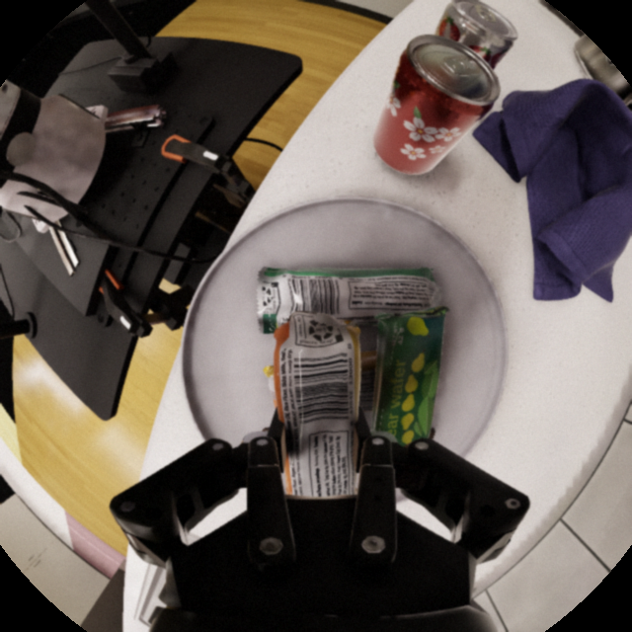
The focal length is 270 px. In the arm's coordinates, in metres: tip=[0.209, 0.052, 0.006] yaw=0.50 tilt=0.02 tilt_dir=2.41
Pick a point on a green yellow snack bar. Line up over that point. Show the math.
Green yellow snack bar: at (408, 364)
Where the gripper would land: (318, 403)
Offset right in the picture ≈ 0.054 m
Offset up in the picture ≈ 0.032 m
Picture right, in the arm's axes = (cos(yaw), sin(yaw)) = (cos(0.50), sin(0.50)) = (0.878, 0.479)
Picture up, in the arm's axes = (-sin(yaw), cos(yaw)) = (-0.479, 0.878)
Move = offset right * picture right + offset up * picture up = 0.054 * (0.878, 0.479) + 0.032 * (-0.479, 0.878) = (0.032, 0.054) m
Target = tip + move = (0.209, 0.052) + (0.032, 0.054) = (0.241, 0.106) m
Length of the move = sqrt(0.032^2 + 0.054^2) = 0.063 m
Lined up before the move (within 0.02 m)? 0.063 >= 0.02, so no
